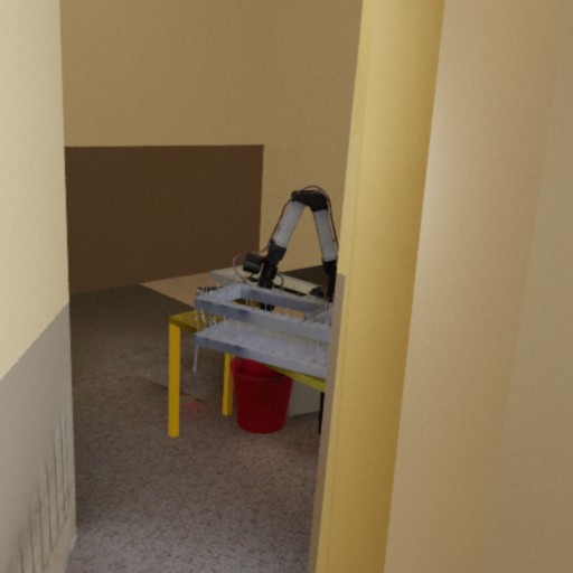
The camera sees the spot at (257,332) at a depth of 238cm.
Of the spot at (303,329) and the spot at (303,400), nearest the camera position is the spot at (303,329).
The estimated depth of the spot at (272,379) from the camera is 270cm.
